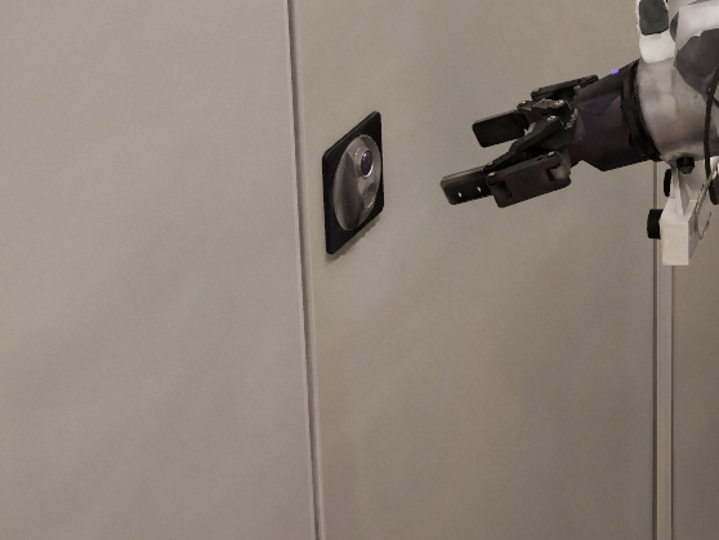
Seen from the camera, the surface at x=447, y=268 lies at a depth of 9.0 feet.
distance from the surface at x=236, y=57 to the surface at x=696, y=5 is roughly 1.1 feet
Along the camera's viewing axis, the surface at x=662, y=464 is 10.7 feet out.
Measured from the camera, the surface at x=693, y=306 is 10.7 feet away.
In this image, the depth of the surface at x=584, y=433 is roughly 10.0 feet.
The range from the camera to the surface at x=343, y=434 is 8.6 feet.
The distance of the surface at x=662, y=464 from the surface at x=584, y=433 is about 0.7 feet.
The camera sees the surface at x=236, y=57 at a depth of 7.7 feet.
